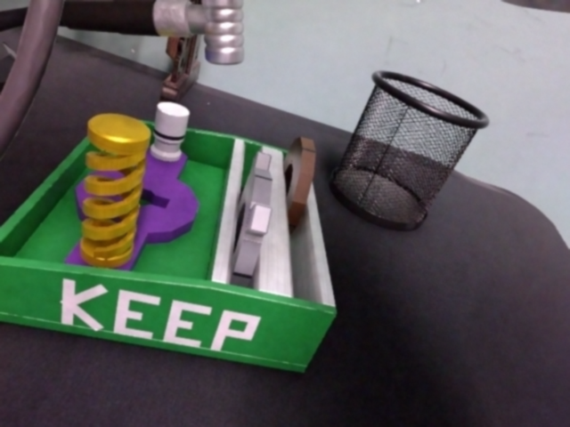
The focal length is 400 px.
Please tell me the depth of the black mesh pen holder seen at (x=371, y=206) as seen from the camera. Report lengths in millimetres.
around 318 mm
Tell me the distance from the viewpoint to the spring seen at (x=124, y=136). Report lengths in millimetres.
around 132 mm
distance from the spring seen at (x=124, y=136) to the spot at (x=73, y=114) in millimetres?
around 205 mm
